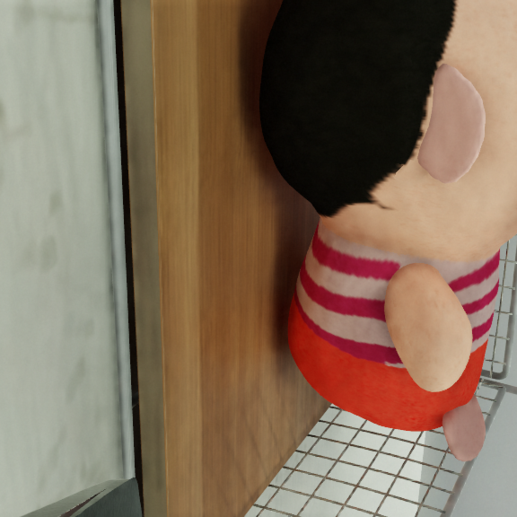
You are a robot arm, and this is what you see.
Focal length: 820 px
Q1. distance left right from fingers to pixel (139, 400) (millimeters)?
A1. left: 61

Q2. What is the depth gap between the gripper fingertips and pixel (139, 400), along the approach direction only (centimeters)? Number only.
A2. 8.0

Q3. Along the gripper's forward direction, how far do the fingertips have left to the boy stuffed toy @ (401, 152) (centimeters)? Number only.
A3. 10.5

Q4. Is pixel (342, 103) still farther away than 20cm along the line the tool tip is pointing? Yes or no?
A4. No

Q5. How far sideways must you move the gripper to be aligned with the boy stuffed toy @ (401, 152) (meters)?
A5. right: 0.012

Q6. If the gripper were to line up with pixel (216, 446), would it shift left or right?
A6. left

